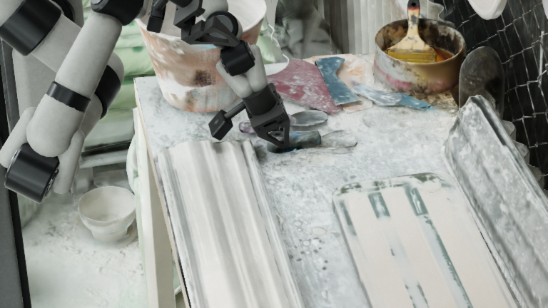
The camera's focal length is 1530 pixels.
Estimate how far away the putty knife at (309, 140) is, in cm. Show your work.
Physical size ≈ 17.3 cm
Edges: (267, 143), (355, 137)
Size in pixels = √((355 − 267)² + (143 − 137)²) = 88 px
Depth = focal length × physical size / size in pixels = 1530 × 17.3 / 88 = 300.8 cm
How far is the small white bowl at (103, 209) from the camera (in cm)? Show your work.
Physical size ≈ 15.2 cm
Edges: (107, 186), (107, 242)
Size in pixels = 242 − 186 = 56 px
Depth = focal length × physical size / size in pixels = 1530 × 15.2 / 56 = 415.3 cm
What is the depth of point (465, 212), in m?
2.71
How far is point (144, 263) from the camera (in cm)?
359.0
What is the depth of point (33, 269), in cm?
387.0
